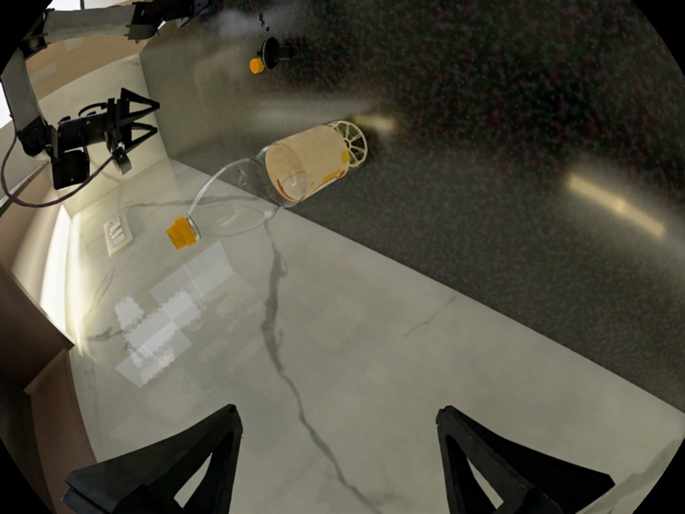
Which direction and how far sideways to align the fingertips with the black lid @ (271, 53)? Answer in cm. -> 10 left
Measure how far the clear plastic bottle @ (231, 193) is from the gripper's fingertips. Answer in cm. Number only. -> 21
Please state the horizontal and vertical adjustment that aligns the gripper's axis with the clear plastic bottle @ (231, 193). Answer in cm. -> 10 left, then 9 up
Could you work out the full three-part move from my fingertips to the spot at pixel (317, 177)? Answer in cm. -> 3 left, then 11 up, then 23 forward
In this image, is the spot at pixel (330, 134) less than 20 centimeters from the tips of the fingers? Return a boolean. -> false
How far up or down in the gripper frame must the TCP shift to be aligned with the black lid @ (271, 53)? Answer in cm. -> 31 up
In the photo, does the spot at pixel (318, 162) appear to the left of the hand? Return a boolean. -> true
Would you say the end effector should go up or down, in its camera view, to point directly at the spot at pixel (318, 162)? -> up
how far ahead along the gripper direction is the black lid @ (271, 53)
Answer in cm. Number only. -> 30
